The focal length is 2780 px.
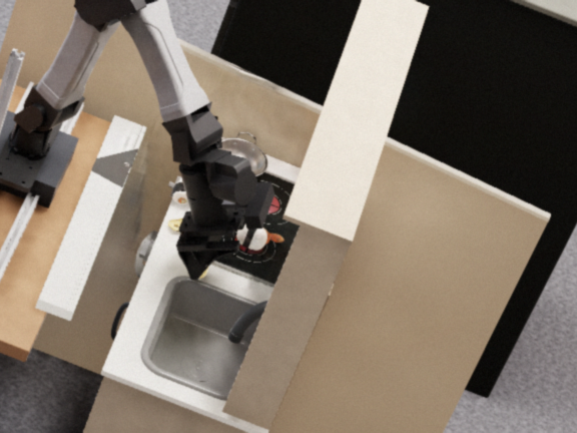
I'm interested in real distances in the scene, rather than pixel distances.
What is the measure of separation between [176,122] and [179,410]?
0.446 m

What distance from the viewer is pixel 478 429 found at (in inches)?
212.05

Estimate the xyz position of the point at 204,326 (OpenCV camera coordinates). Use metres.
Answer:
(-0.135, 0.178, 4.505)

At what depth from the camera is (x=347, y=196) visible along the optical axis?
4.082 m

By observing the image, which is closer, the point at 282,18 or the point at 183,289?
the point at 183,289

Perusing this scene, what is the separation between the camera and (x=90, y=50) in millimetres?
4394

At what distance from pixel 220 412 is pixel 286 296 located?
270mm

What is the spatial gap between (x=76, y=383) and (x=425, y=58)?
0.884 m

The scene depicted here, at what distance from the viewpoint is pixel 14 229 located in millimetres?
4497

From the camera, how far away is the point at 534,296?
5.271 m

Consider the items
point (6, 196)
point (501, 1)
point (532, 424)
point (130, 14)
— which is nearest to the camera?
point (130, 14)

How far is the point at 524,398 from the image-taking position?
5491mm

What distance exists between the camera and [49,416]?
16.626ft

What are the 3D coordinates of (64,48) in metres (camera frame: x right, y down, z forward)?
(-0.356, -0.267, 4.425)

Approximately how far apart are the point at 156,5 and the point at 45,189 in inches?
16.98

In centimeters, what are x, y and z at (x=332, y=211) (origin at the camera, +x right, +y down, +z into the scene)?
(6.3, -0.7, 404.7)

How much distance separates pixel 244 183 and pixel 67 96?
1.151 ft

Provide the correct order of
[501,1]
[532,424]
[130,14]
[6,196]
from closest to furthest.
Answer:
[130,14]
[6,196]
[501,1]
[532,424]

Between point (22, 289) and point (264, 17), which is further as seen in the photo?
point (264, 17)

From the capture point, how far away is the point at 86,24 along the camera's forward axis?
14.301 feet

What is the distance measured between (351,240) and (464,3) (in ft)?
3.296

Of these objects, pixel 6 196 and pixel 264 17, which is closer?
pixel 6 196

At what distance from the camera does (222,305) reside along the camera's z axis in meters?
4.486
